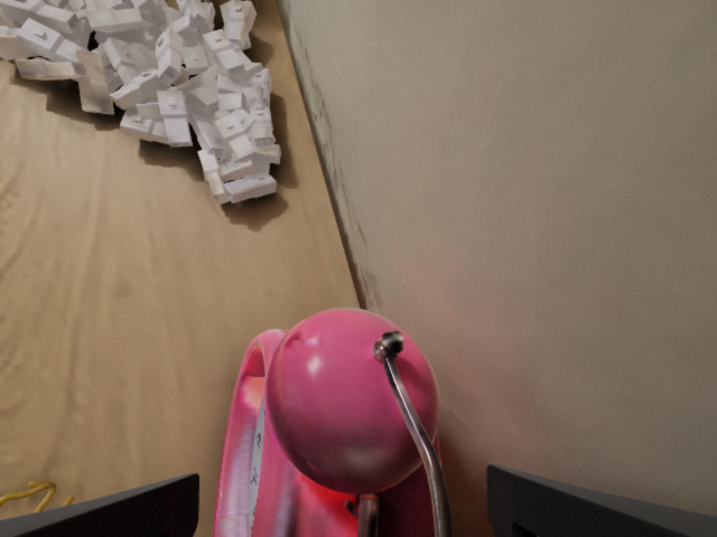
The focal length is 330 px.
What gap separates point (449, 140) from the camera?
107mm

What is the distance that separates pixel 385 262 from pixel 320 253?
0.05 meters

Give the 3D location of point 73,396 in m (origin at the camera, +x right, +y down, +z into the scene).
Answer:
(-0.129, 0.058, 0.148)

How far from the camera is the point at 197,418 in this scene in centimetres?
15.9

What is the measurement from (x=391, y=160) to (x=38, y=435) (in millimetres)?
193

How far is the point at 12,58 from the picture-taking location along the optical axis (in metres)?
0.17

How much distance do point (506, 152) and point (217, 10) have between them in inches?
9.46

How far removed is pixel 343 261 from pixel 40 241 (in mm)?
152

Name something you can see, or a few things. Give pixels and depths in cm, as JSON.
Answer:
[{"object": "white connector housing", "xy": [136, 122], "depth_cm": 17.3}]

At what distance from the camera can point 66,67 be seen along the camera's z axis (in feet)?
0.54

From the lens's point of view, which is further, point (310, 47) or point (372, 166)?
point (310, 47)

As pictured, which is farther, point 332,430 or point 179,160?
point 179,160

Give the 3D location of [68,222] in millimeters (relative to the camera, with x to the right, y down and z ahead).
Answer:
(-146, -23, 165)

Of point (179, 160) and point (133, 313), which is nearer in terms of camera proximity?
point (133, 313)

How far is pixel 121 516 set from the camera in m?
0.06

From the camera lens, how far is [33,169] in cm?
16.7

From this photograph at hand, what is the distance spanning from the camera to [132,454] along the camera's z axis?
0.15 metres

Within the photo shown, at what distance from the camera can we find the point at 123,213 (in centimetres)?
17.4
